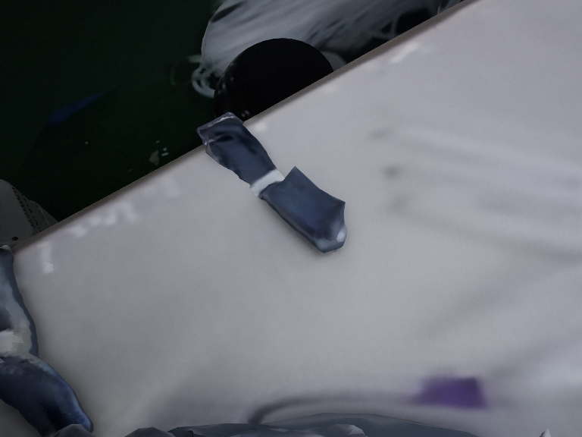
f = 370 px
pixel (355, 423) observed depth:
28 cm
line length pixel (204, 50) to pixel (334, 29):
61 cm
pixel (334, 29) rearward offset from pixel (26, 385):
92 cm
